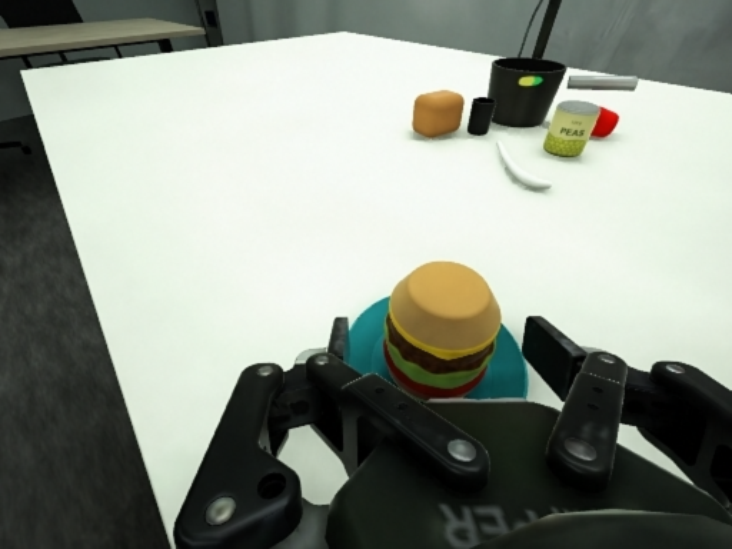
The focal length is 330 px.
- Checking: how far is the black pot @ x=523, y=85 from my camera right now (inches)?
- approx. 16.4in
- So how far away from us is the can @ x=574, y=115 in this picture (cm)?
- approx. 35.4cm
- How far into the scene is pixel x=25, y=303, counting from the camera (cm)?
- approx. 130.9cm
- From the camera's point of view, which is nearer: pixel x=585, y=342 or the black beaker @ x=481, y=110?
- pixel x=585, y=342
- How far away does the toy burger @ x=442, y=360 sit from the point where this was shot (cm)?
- approx. 13.5cm
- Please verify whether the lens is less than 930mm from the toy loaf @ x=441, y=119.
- yes
